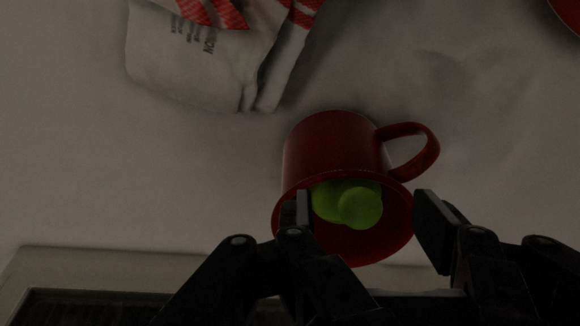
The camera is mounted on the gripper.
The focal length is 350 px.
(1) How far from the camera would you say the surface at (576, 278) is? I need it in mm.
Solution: 95 mm
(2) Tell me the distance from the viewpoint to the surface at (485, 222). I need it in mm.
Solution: 341 mm
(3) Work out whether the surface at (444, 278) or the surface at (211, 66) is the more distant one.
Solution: The surface at (444, 278)
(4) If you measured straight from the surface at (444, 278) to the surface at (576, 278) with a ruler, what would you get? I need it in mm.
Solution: 311 mm
